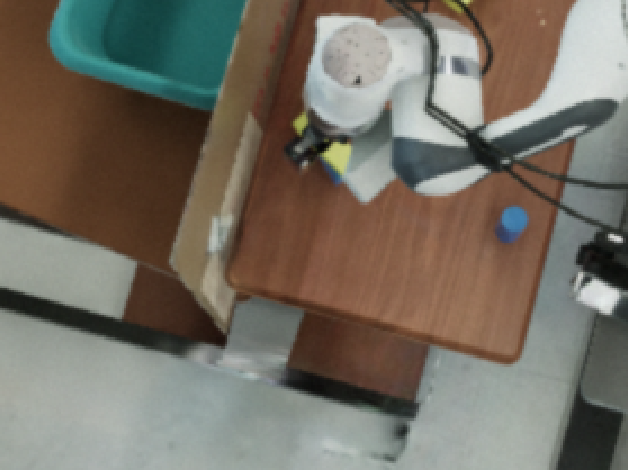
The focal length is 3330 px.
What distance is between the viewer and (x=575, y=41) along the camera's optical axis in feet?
10.908

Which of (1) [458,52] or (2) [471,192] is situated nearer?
(1) [458,52]

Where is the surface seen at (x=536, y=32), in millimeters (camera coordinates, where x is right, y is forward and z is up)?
(259, 3852, 235)

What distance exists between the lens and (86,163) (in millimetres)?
3921

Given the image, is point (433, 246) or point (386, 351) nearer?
point (433, 246)

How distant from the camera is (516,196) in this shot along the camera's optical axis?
3808 millimetres

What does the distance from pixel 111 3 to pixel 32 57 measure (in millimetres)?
113

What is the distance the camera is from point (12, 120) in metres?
3.925

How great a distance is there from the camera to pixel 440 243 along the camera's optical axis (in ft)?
12.431

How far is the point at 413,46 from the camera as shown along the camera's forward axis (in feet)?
11.209

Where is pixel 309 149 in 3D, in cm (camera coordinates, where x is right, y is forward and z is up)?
(-0.5, 362.6, 9.3)

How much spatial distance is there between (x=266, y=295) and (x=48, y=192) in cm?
31.8

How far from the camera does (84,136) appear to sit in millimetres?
3927

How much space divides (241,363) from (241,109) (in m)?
0.717

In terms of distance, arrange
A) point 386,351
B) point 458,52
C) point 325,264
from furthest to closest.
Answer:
1. point 386,351
2. point 325,264
3. point 458,52

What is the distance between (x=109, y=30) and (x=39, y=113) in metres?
0.130

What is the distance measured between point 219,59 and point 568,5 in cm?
42.1

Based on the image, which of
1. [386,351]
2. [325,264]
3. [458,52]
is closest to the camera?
[458,52]

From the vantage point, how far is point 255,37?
373.3 centimetres

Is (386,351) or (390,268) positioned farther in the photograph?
(386,351)

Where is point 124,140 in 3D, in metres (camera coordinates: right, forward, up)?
(-0.223, 3.930, 0.112)

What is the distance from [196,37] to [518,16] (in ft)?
1.281

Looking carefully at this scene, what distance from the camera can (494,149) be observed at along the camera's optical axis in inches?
132.69
